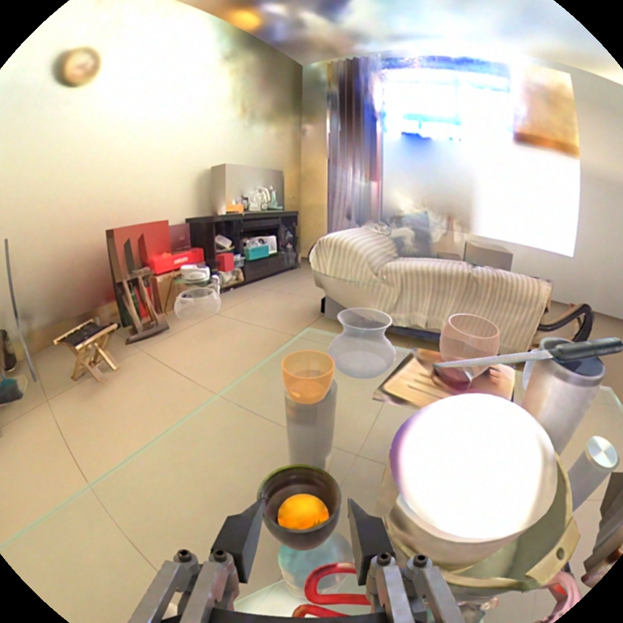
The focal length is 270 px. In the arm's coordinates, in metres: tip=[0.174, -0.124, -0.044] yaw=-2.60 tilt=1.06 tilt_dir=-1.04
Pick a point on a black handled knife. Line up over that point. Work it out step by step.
Black handled knife: at (607, 346)
Going straight down, the gripper lands at: (305, 532)
Offset right in the image: about 0.297 m
Offset up in the image: about 0.048 m
Image right, in the arm's axes = (cos(yaw), sin(yaw)) = (cos(-2.60), sin(-2.60)) = (-0.857, -0.516)
Image up, in the arm's axes = (-sin(yaw), cos(yaw)) = (0.516, -0.857)
Move = offset right * image right + offset up * image up = 0.297 * (-0.857, -0.516) + 0.048 * (0.516, -0.857) = (-0.230, -0.194) m
Goal = tip + move = (0.174, -0.124) + (-0.230, -0.194) = (-0.056, -0.318) m
Length of the move = sqrt((-0.230)^2 + (-0.194)^2) = 0.301 m
Lined up already (within 0.02 m)? 0.301 >= 0.02, so no
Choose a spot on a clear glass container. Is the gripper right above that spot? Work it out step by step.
Clear glass container: at (367, 333)
Going straight down, the gripper lands at: (305, 532)
Offset right in the image: about 0.081 m
Offset up in the image: about 0.247 m
Image right, in the arm's axes = (cos(yaw), sin(yaw)) = (cos(-2.60), sin(-2.60)) = (-0.857, -0.516)
Image up, in the arm's axes = (-sin(yaw), cos(yaw)) = (0.516, -0.857)
Move = offset right * image right + offset up * image up = 0.081 * (-0.857, -0.516) + 0.247 * (0.516, -0.857) = (0.058, -0.253) m
Goal = tip + move = (0.174, -0.124) + (0.058, -0.253) = (0.232, -0.377) m
Length of the move = sqrt(0.058^2 + (-0.253)^2) = 0.260 m
Lined up (within 0.02 m)? 0.260 >= 0.02, so no
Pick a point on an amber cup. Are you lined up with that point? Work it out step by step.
Amber cup: at (312, 386)
Going straight down, the gripper lands at: (305, 532)
Offset right in the image: about 0.006 m
Offset up in the image: about 0.182 m
Image right, in the arm's axes = (cos(yaw), sin(yaw)) = (cos(-2.60), sin(-2.60)) = (-0.857, -0.516)
Image up, in the arm's axes = (-sin(yaw), cos(yaw)) = (0.516, -0.857)
Move = offset right * image right + offset up * image up = 0.006 * (-0.857, -0.516) + 0.182 * (0.516, -0.857) = (0.089, -0.159) m
Goal = tip + move = (0.174, -0.124) + (0.089, -0.159) = (0.263, -0.283) m
Length of the move = sqrt(0.089^2 + (-0.159)^2) = 0.182 m
Lined up (within 0.02 m)? 0.182 >= 0.02, so no
